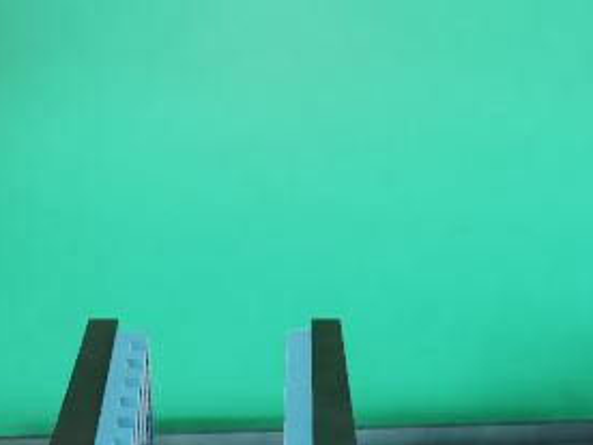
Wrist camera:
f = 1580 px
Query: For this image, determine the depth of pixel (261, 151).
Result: About 331 mm
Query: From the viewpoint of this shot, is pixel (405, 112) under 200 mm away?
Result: Nope
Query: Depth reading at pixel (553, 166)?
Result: About 327 mm
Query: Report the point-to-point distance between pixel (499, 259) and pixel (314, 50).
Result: About 62 mm
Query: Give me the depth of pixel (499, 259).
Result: About 319 mm
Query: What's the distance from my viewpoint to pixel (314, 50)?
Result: About 341 mm
